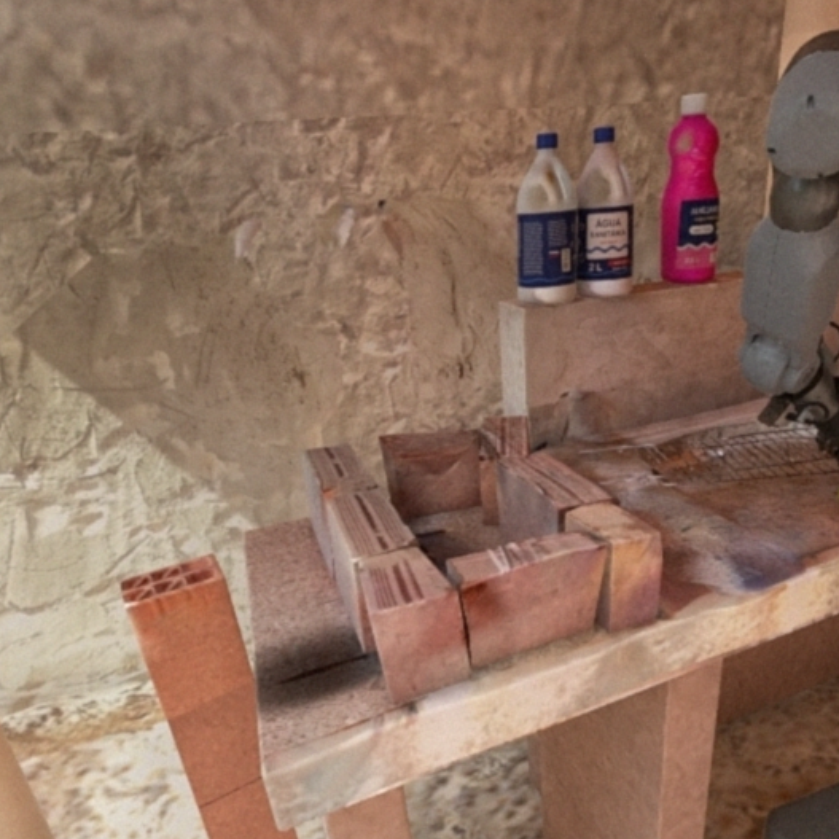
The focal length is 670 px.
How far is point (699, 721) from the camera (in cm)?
96.5
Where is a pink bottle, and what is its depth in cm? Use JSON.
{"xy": [683, 234], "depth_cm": 128.2}
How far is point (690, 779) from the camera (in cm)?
101.0
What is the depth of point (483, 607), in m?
0.703
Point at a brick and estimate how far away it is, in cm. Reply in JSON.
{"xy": [495, 602], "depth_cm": 71.0}
